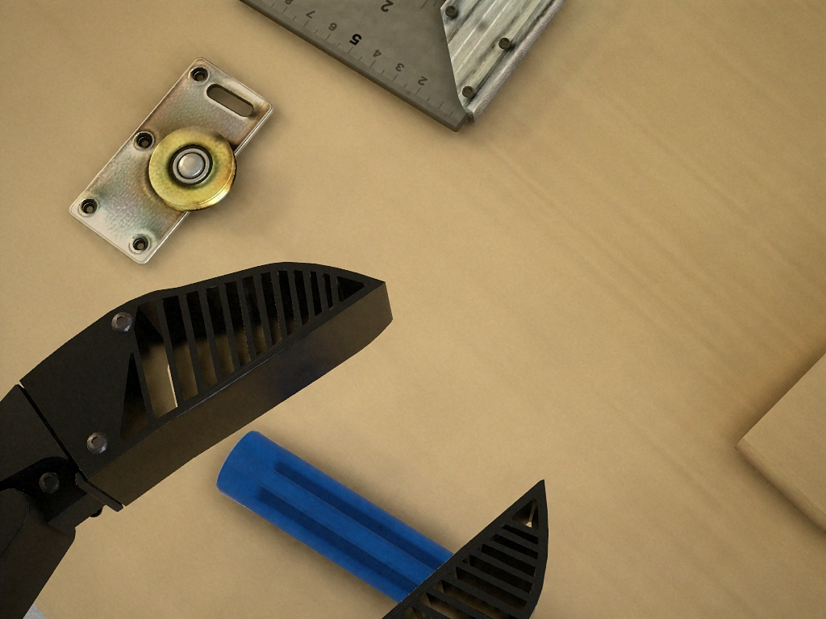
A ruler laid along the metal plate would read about 3 in.
